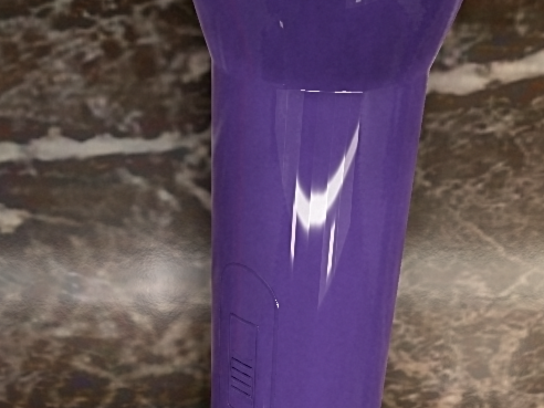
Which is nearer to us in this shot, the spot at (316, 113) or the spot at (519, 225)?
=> the spot at (316, 113)
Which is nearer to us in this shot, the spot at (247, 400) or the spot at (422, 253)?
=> the spot at (247, 400)
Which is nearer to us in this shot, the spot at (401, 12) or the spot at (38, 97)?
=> the spot at (401, 12)
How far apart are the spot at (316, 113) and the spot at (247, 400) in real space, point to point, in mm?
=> 56 millimeters
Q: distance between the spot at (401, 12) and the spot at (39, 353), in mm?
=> 113 millimeters
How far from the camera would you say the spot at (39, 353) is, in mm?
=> 182 millimeters
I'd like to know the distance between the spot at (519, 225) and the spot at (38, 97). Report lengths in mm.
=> 102 millimeters
